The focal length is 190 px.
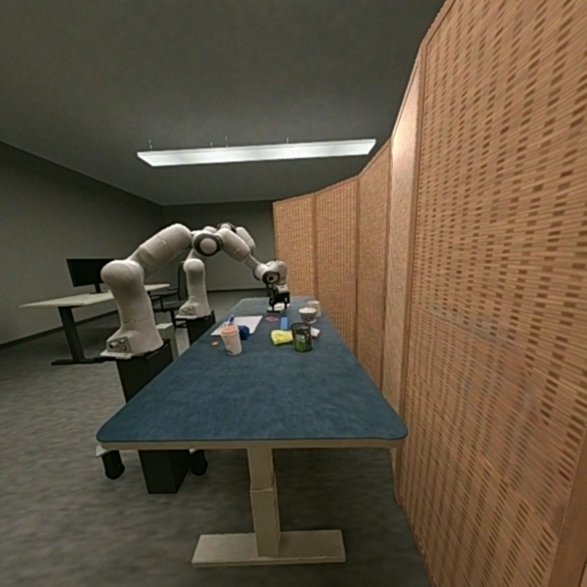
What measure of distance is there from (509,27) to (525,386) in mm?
658

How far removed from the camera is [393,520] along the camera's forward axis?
788mm

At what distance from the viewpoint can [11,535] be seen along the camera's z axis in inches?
31.57

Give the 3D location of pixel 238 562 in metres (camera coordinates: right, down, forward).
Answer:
(-0.198, 0.978, 0.686)

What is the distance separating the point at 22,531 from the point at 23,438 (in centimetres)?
78.1

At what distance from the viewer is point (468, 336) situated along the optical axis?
0.46 meters

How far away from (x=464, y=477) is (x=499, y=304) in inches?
17.52

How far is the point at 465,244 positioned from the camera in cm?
45.7

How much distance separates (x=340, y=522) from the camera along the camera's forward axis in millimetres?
790

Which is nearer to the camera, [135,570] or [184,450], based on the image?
[135,570]

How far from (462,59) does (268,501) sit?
1360 mm

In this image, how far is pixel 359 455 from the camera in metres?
1.05

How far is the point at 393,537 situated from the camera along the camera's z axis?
740 mm

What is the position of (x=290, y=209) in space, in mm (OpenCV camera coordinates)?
(-35, -913, 2056)

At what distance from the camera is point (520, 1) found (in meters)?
0.33

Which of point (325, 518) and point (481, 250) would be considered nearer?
point (481, 250)

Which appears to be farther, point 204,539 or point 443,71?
point 204,539
